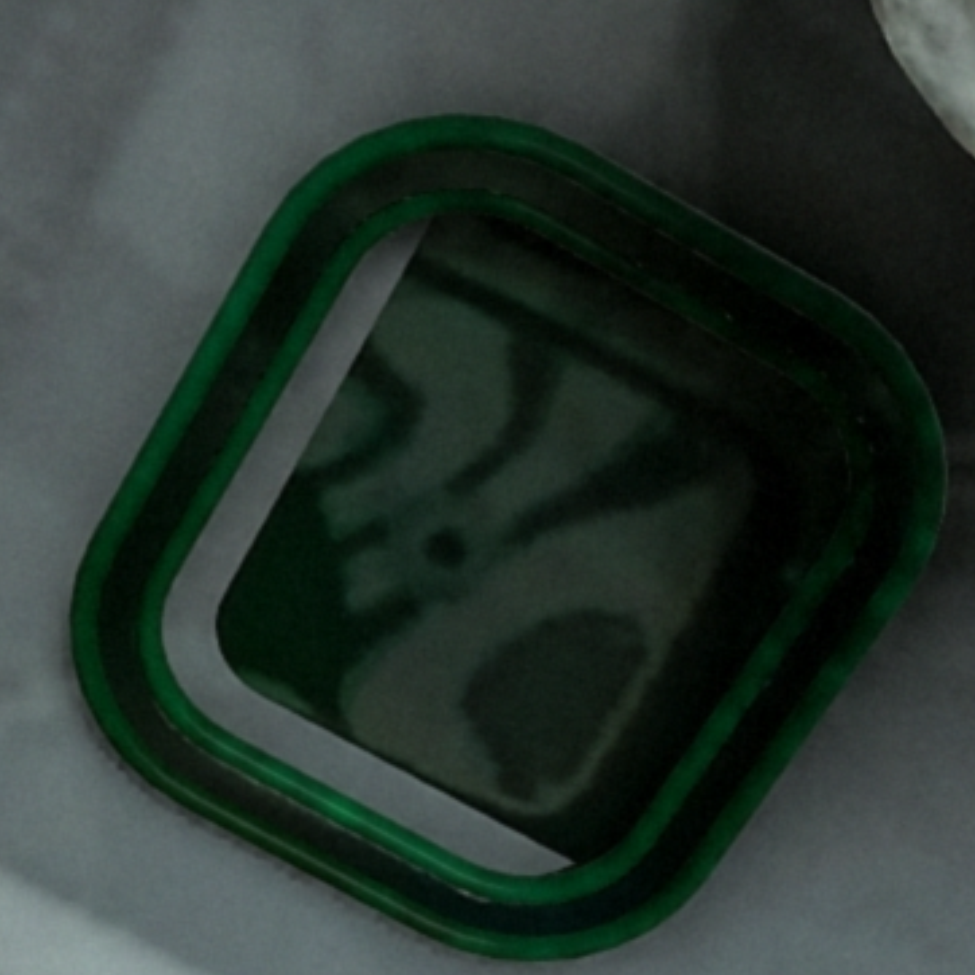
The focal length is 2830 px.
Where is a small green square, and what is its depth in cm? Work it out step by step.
Position in the image: (588, 561)
Edge pixels: (187, 363), (818, 724)
Apparent size = sqrt((818 - 187)^2 + (724 - 363)^2) = 727 px
Real size ≈ 7.8 cm
Depth = focal length * real size / apparent size = 2830 * 7.8 / 727 = 30.4 cm
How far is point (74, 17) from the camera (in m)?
0.28
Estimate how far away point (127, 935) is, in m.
0.32
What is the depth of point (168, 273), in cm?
29.3
